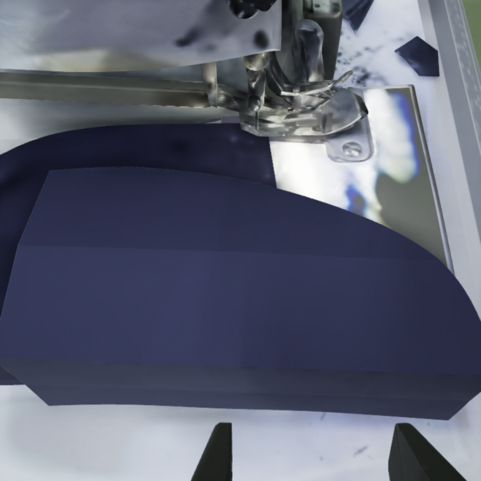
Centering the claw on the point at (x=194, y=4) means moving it 0.03 m to the left and 0.08 m up.
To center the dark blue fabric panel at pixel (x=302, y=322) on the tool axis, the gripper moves 0.01 m to the right and 0.02 m down.
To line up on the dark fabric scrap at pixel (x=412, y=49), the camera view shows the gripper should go up.
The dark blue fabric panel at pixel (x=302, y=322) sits 0.07 m from the gripper's fingertips.
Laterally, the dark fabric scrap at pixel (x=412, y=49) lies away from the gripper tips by 0.10 m to the right.
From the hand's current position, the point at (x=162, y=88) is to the left.
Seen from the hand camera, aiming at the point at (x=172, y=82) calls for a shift up.
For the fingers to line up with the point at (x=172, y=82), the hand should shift 0.04 m to the left.
